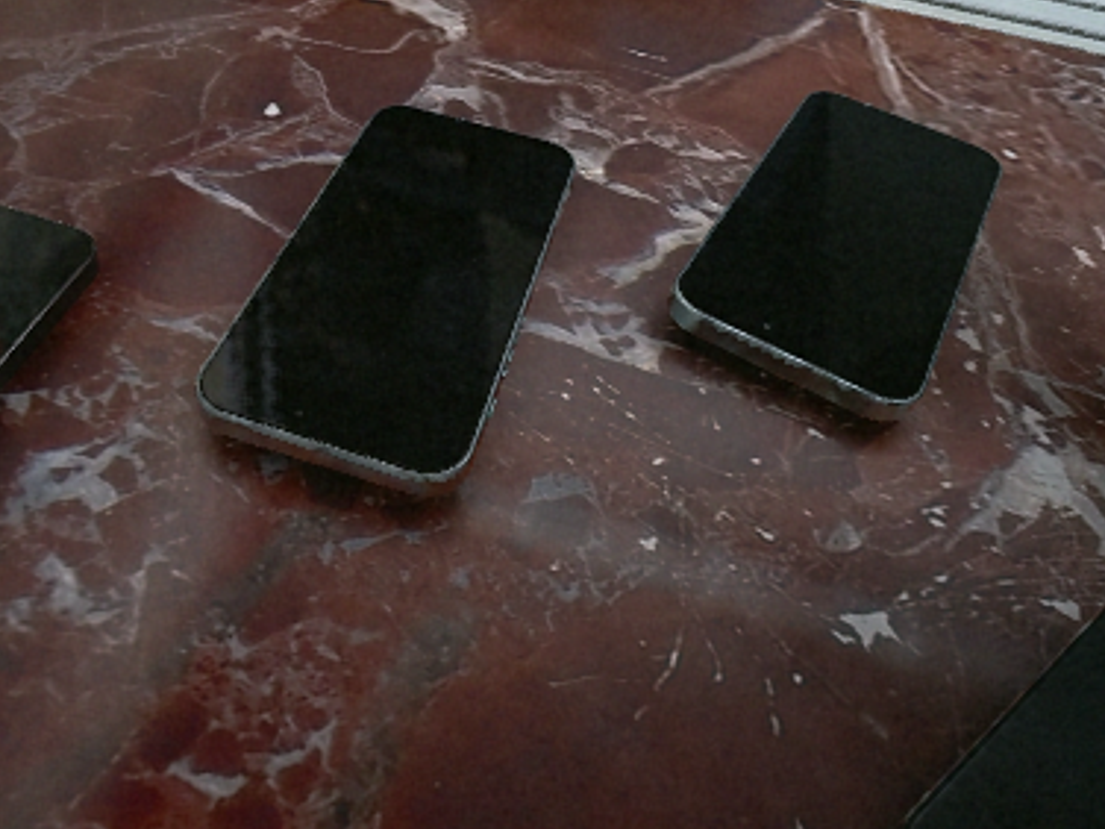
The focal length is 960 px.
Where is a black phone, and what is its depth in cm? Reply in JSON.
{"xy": [862, 321], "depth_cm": 26.9}
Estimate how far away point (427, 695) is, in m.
0.201
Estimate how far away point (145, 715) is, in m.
0.193
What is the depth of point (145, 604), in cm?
21.0
